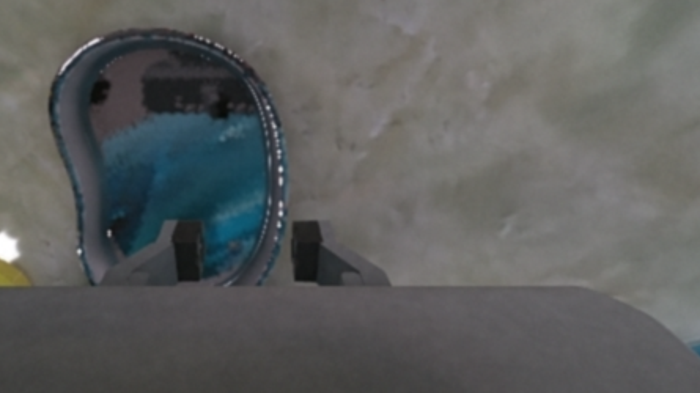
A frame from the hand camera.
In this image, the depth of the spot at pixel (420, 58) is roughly 0.218 metres.
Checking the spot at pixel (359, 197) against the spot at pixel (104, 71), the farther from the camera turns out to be the spot at pixel (359, 197).
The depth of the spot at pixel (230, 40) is 0.185 metres.
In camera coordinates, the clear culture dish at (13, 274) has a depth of 0.206 metres.
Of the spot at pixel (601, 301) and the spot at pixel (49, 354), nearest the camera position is the spot at pixel (49, 354).
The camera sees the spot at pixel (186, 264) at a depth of 0.125 metres.
